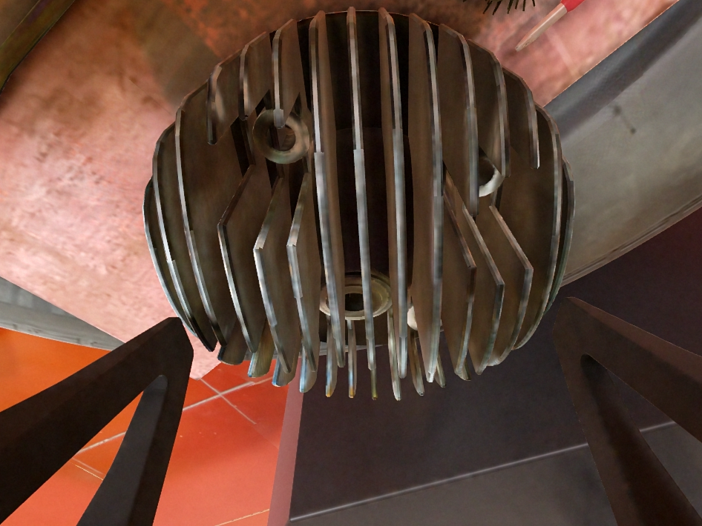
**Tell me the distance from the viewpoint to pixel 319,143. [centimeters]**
Roughly 8.7cm.

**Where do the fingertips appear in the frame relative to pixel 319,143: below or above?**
The fingertips appear below pixel 319,143 in the frame.

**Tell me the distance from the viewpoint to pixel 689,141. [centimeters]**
Roughly 16.0cm.

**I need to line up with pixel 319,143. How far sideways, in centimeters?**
It comes to 1.1cm to the left.

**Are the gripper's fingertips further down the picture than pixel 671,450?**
No.

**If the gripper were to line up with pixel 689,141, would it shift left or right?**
The answer is right.

